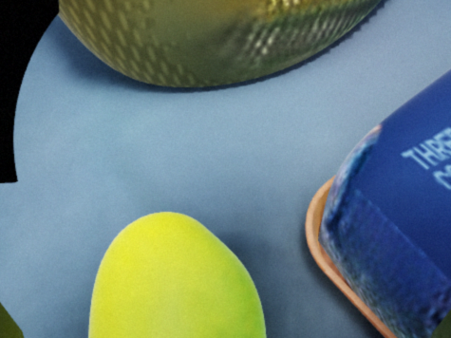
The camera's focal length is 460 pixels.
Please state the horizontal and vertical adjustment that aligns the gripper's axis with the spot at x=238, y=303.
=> Right by 0.6 centimetres, then down by 1.4 centimetres.
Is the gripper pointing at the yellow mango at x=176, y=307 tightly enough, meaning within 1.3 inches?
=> Yep.
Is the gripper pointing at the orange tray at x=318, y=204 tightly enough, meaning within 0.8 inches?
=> Nope.
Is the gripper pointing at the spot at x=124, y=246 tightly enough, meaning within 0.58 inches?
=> Nope.
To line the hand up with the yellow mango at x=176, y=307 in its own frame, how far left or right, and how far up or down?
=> Left by 1.4 centimetres, then down by 1.3 centimetres.
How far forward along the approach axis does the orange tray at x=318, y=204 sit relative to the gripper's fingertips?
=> Approximately 10.6 centimetres.
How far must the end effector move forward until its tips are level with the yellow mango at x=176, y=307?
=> Approx. 4.6 centimetres.
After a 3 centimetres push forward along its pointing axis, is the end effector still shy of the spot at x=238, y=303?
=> Yep.
